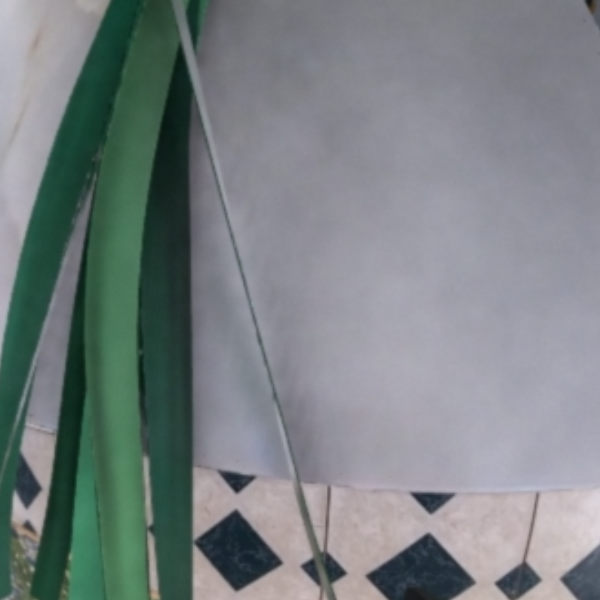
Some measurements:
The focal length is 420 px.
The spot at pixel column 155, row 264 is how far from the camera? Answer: roughly 11.0 centimeters
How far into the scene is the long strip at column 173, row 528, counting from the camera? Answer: roughly 10.9 centimeters
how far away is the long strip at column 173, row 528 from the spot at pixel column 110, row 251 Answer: roughly 8.2 centimeters
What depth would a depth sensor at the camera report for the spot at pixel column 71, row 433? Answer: roughly 13.1 centimeters
